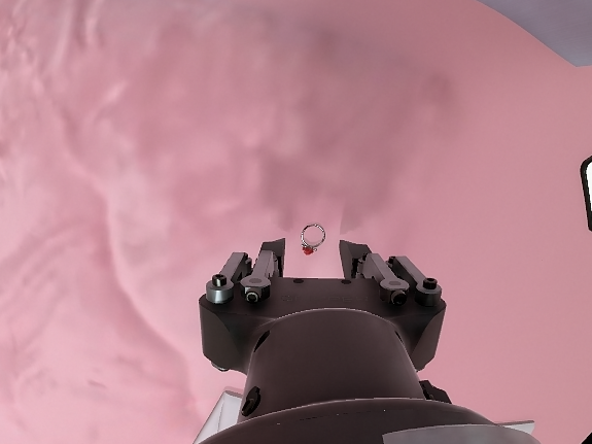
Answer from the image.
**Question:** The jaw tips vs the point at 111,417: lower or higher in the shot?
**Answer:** Higher.

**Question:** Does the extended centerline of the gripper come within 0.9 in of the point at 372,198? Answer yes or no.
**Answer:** No.

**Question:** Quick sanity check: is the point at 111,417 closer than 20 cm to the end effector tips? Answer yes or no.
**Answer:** No.

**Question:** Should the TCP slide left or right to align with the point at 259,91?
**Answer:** Left.

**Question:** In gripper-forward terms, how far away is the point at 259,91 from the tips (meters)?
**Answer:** About 0.008 m.

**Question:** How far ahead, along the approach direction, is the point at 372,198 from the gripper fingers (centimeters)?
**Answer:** About 1.2 cm.

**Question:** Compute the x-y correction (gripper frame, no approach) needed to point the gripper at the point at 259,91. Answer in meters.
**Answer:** Left 0.036 m and up 0.102 m.

